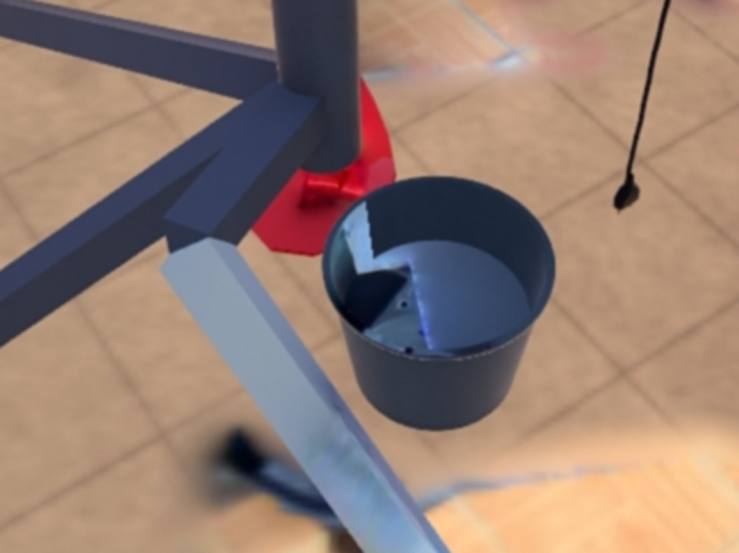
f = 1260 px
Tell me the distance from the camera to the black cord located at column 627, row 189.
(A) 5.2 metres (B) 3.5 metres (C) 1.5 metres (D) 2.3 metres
C
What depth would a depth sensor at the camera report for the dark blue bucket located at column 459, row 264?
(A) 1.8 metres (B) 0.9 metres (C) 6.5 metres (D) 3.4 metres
A
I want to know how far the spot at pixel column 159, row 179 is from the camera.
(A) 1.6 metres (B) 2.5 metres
A
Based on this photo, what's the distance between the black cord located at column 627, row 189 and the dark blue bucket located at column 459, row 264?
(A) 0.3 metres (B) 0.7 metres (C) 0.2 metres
A
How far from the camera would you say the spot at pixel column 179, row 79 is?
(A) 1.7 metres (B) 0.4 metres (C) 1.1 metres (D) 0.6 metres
A
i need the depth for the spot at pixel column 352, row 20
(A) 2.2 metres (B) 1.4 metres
B
